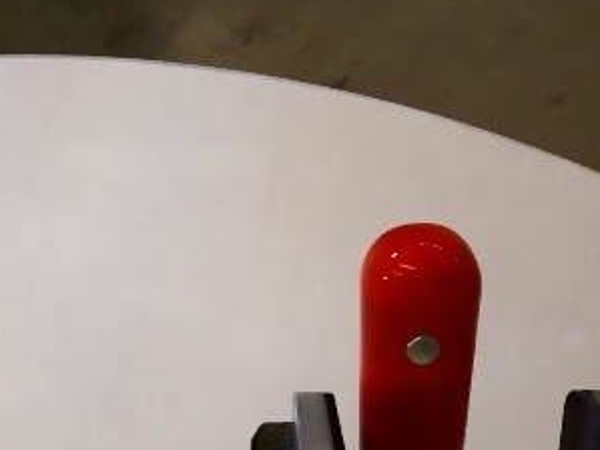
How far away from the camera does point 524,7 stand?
1252 millimetres

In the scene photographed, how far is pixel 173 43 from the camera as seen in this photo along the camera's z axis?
48.30 inches

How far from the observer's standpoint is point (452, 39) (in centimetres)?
123.4

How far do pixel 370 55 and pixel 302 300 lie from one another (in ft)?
3.042

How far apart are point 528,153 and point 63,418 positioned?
0.174 m

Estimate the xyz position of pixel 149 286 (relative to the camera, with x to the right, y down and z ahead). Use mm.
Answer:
(-49, 20, 327)

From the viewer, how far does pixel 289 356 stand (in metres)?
0.319

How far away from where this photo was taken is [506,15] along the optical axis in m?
1.247

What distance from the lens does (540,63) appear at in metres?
1.222

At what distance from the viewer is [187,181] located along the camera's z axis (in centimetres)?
34.2

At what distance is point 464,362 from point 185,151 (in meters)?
0.207

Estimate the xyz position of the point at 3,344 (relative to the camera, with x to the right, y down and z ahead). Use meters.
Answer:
(-0.095, 0.038, 0.318)

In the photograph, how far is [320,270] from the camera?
1.084 feet

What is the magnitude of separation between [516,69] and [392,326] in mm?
1109

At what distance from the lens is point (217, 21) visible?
1240 mm

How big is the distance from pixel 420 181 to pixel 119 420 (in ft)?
0.410

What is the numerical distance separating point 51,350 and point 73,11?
38.98 inches

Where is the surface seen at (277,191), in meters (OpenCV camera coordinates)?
(-0.008, -0.011, 0.341)
